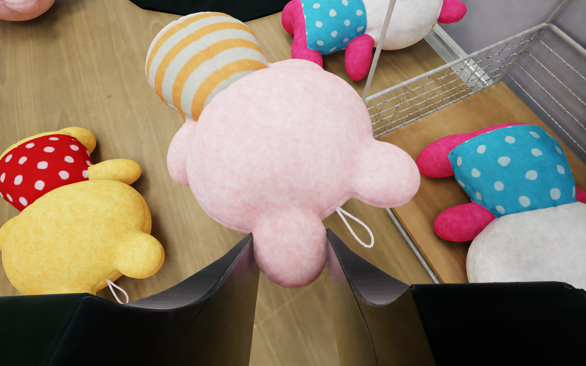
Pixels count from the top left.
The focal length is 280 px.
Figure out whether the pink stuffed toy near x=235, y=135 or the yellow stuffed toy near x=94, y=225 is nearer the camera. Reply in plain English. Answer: The pink stuffed toy is closer.
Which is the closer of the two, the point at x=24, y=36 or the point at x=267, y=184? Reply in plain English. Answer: The point at x=267, y=184.
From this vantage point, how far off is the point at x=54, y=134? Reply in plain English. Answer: 279 millimetres from the camera.
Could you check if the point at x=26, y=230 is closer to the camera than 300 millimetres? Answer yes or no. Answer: Yes
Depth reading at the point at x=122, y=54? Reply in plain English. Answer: Its depth is about 388 millimetres.
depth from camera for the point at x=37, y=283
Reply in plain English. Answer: 206 millimetres or so.
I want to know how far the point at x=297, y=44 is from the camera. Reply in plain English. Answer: Roughly 317 millimetres from the viewpoint.
